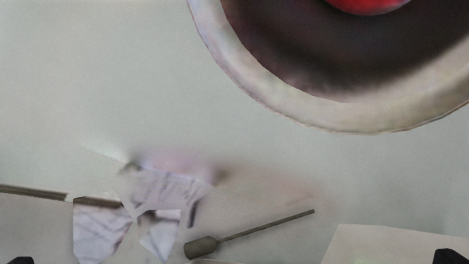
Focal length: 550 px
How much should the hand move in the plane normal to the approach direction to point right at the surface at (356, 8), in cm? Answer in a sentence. You point straight at the surface at (356, 8) after moving 4.0 cm to the right and 2.6 cm up.
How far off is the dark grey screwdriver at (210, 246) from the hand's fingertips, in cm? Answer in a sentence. From the fingertips, the distance to the dark grey screwdriver comes to 33.3 cm.
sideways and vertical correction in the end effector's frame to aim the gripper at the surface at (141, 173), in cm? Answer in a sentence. Move the gripper 7.5 cm to the left and 17.2 cm down.
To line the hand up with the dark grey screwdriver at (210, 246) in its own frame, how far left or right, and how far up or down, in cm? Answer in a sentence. It's 1.8 cm to the left and 21.7 cm down in the gripper's frame.
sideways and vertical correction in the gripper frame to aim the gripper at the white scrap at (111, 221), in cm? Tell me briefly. You'd move 10.1 cm to the left and 20.9 cm down.
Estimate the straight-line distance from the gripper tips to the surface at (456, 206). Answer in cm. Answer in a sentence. The Euclidean distance from the gripper fingertips to the surface at (456, 206) is 37.5 cm.
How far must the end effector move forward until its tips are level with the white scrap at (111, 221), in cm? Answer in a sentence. The forward distance from the fingertips along the gripper's pointing direction to the white scrap at (111, 221) is 27.3 cm.
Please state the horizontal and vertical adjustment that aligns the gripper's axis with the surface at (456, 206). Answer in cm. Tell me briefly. You'd move 17.9 cm to the right and 19.1 cm down.
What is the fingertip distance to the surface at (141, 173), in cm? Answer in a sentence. The gap from the gripper tips to the surface at (141, 173) is around 34.4 cm.
